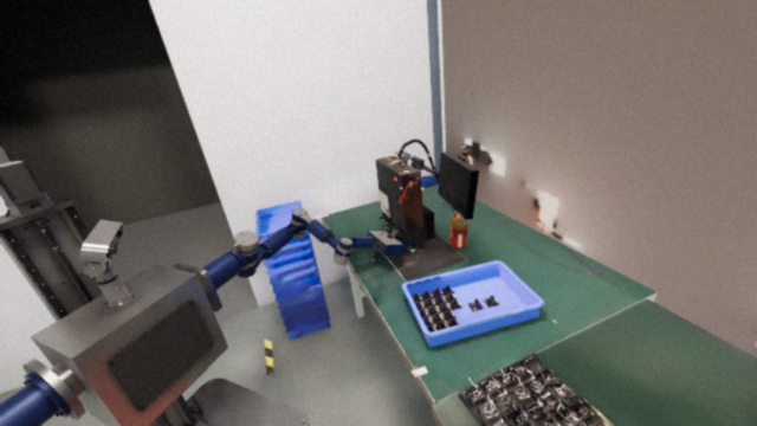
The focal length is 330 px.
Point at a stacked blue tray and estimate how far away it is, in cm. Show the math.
Location: (288, 256)
Opposite edges: (265, 264), (310, 245)
Span in the image = √((310 - 265)² + (264 - 245)²) = 49 px
Real span ≈ 26.8 cm
Distance = focal length · real span / span in the image = 330 · 26.8 / 49 = 180.5 cm
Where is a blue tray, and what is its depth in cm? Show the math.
Location: (508, 288)
Opposite edges: (415, 315), (527, 284)
Span in the image = √((527 - 415)² + (315 - 284)²) = 116 px
Real span ≈ 37.7 cm
Distance = focal length · real span / span in the image = 330 · 37.7 / 116 = 107.3 cm
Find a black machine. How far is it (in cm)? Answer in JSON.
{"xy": [415, 217], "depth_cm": 129.3}
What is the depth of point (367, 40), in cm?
198.9
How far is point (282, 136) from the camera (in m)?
2.00
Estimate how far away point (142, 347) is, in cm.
73.7
